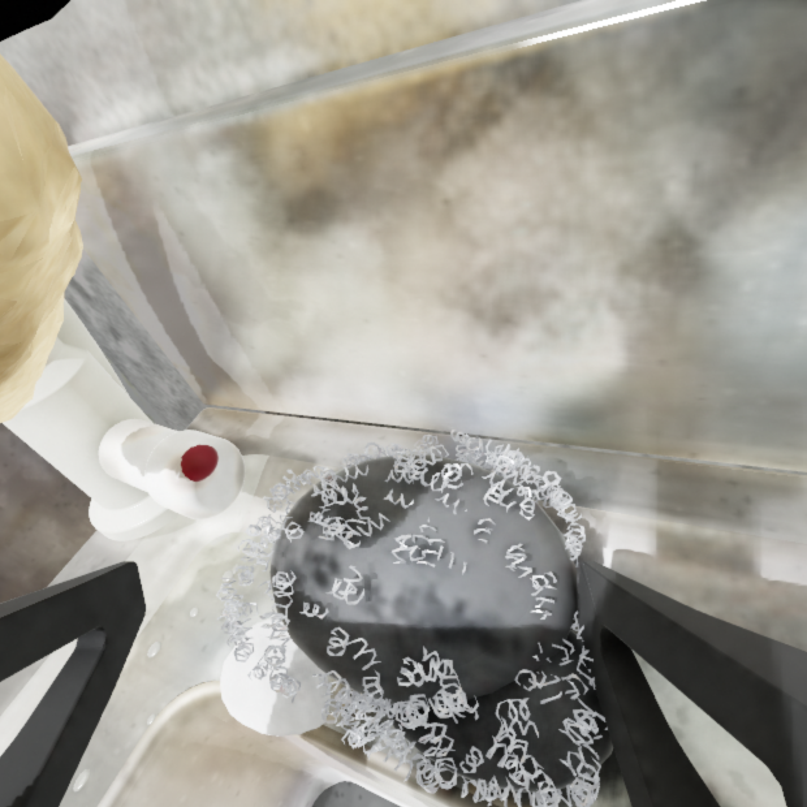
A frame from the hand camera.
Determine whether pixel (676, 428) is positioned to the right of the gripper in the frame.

yes

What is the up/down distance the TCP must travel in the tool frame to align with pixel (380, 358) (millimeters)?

up: 36 mm

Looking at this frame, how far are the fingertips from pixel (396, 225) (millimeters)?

90 mm

